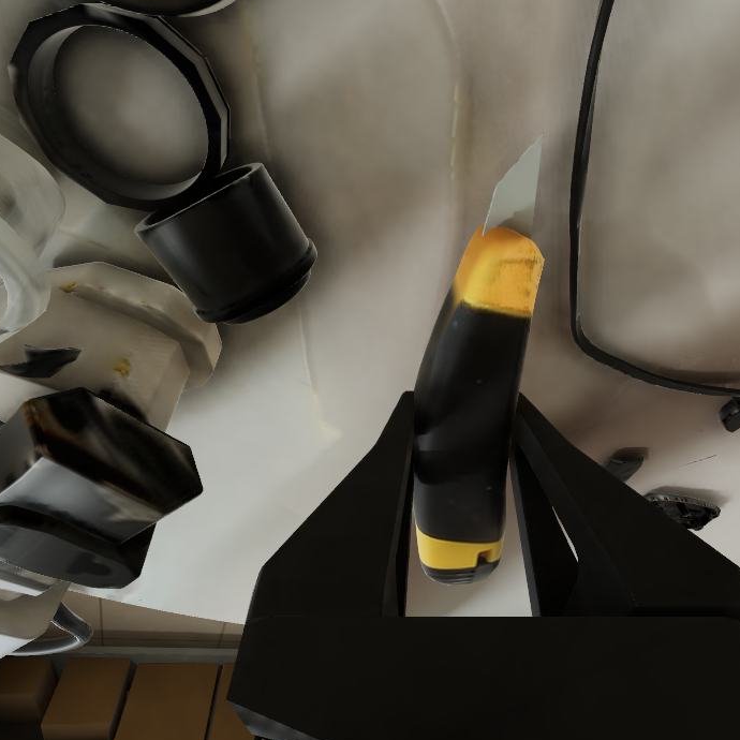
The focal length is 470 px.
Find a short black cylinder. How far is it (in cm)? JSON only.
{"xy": [217, 267], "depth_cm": 9.9}
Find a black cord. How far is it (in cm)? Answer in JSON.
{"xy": [605, 2], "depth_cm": 9.2}
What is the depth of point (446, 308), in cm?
11.9
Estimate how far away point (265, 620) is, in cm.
6.4
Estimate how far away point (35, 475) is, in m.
0.079
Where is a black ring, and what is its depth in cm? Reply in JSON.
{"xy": [108, 189], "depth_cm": 10.9}
